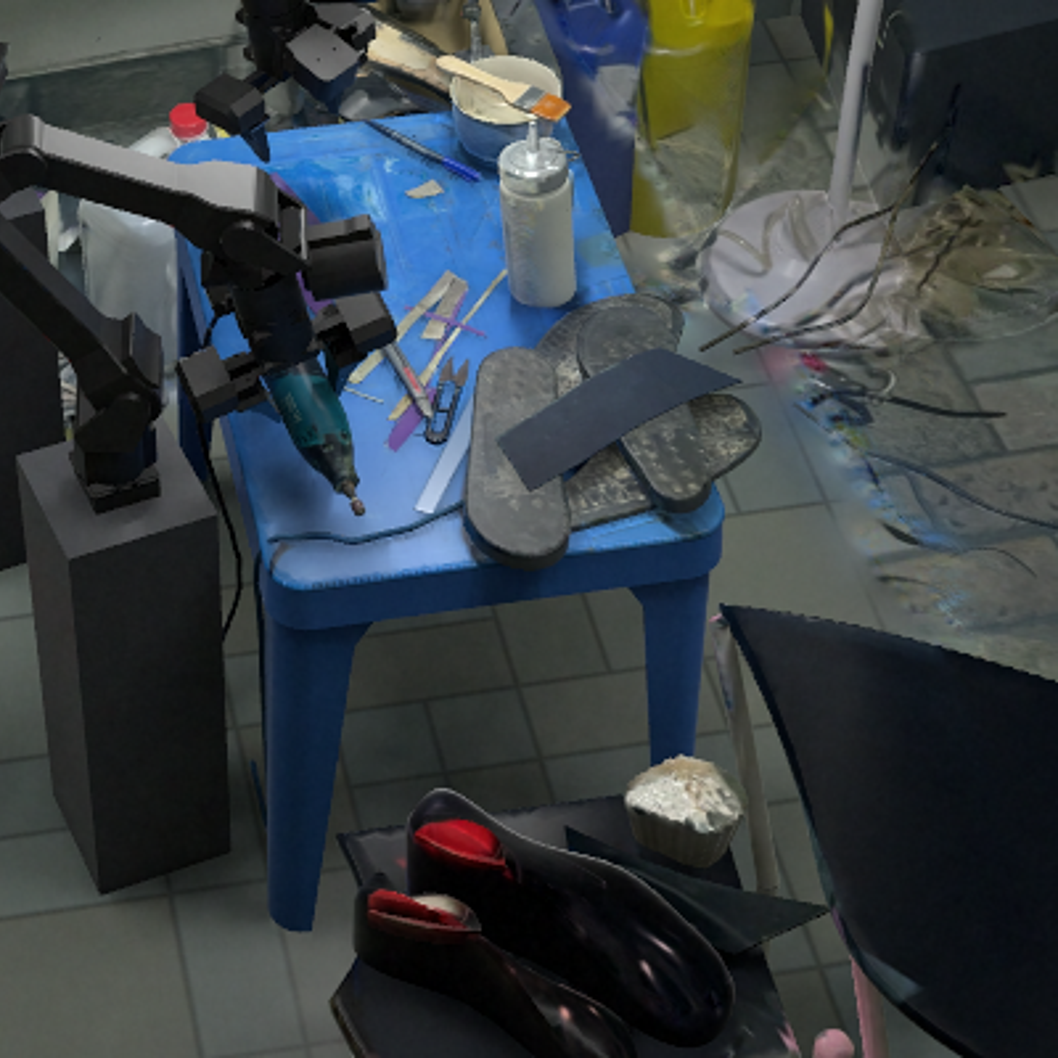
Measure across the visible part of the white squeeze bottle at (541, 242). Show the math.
Physical span: about 6.3 cm
Opposite edges: (505, 245), (573, 241)
Span in pixels = sqrt((573 - 505)^2 + (245 - 241)^2) = 68 px
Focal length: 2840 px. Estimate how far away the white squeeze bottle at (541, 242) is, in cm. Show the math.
Depth = focal length * physical span / span in pixels = 2840 * 6.3 / 68 = 263.1 cm
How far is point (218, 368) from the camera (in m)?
2.414
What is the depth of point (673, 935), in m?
2.325
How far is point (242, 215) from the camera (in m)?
2.263
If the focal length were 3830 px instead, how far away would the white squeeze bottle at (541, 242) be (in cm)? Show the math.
Depth = focal length * physical span / span in pixels = 3830 * 6.3 / 68 = 354.8 cm
